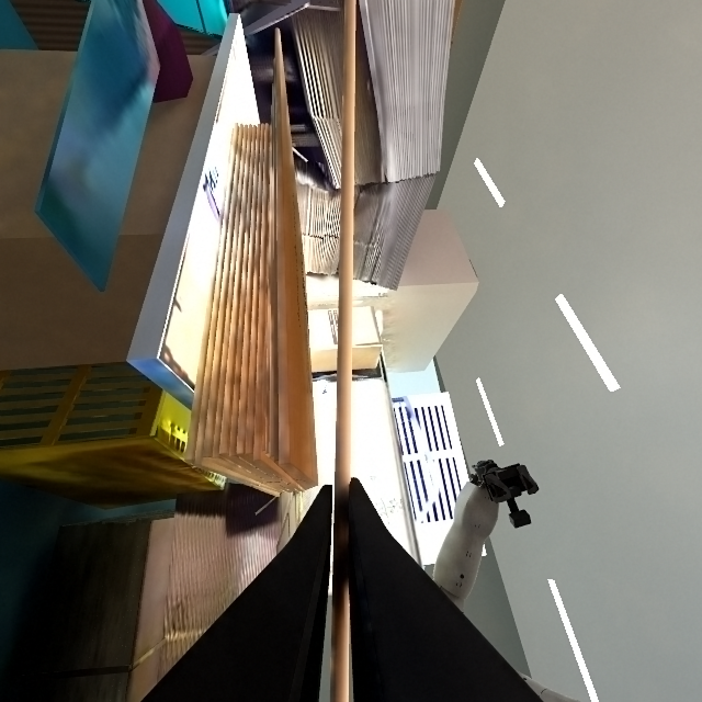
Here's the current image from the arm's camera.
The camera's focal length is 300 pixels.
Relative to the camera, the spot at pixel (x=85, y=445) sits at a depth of forty-four centimetres.
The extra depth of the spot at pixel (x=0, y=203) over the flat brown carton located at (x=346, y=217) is eighteen centimetres.
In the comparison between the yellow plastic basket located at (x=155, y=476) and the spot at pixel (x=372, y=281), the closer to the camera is the yellow plastic basket located at (x=155, y=476).
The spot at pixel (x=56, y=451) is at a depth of forty-four centimetres.
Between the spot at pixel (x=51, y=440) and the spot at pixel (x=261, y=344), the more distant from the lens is the spot at pixel (x=51, y=440).
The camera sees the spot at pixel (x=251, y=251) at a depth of thirty centimetres.
